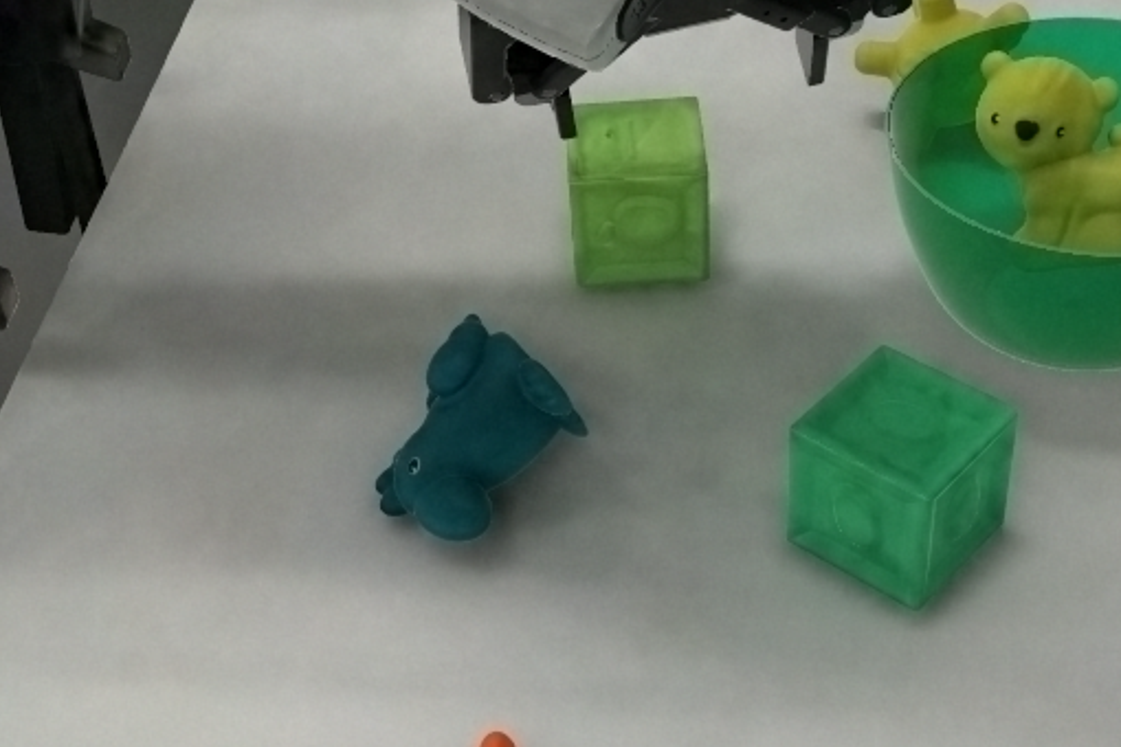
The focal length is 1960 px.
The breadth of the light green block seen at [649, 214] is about 5.3 cm.
